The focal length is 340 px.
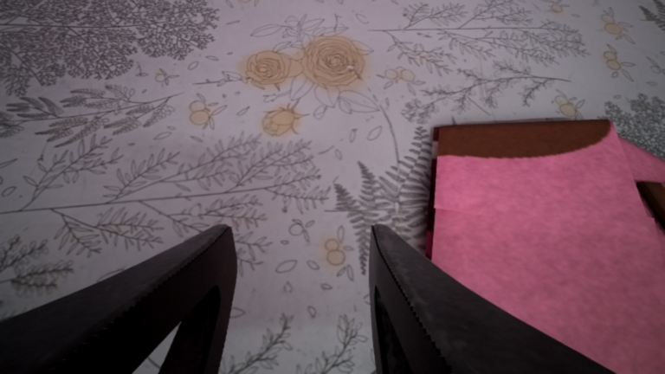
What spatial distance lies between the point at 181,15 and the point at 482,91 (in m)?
0.201

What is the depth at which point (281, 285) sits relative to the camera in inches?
6.33

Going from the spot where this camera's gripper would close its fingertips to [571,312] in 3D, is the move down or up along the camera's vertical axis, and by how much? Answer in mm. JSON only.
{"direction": "down", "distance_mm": 36}

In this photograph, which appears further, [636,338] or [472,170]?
[472,170]

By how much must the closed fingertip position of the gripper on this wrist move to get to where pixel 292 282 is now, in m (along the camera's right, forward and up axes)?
(-0.012, 0.079, -0.031)

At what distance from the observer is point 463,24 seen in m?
0.238

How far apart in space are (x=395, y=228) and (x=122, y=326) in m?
0.149

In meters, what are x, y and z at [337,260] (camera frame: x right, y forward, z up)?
(0.002, 0.168, -0.036)

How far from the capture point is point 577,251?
147 millimetres

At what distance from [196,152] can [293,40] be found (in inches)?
3.85

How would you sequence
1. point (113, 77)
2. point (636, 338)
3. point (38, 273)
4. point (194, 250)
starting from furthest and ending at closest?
1. point (113, 77)
2. point (38, 273)
3. point (636, 338)
4. point (194, 250)

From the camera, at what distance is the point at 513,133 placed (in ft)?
0.613

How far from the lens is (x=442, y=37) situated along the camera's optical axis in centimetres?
23.2

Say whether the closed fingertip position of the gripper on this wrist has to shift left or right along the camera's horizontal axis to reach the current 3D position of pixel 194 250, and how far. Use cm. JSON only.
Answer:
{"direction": "left", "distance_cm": 1.8}

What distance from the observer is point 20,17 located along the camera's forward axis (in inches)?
8.15

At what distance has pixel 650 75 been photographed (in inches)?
9.27

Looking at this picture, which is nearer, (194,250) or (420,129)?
(194,250)

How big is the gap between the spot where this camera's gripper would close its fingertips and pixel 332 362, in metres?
0.092

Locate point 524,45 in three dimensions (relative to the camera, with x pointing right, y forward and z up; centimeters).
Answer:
(13.4, 23.6, 9.9)

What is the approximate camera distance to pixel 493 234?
156mm

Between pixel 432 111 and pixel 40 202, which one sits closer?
pixel 40 202

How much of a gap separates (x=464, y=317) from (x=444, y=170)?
14.5 cm

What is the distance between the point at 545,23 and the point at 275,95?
0.673 feet

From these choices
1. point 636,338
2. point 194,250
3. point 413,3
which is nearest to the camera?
point 194,250

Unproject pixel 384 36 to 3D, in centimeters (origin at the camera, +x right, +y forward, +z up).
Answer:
(3.5, 22.7, 10.1)

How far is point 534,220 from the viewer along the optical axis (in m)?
0.156

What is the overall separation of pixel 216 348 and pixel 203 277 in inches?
0.70
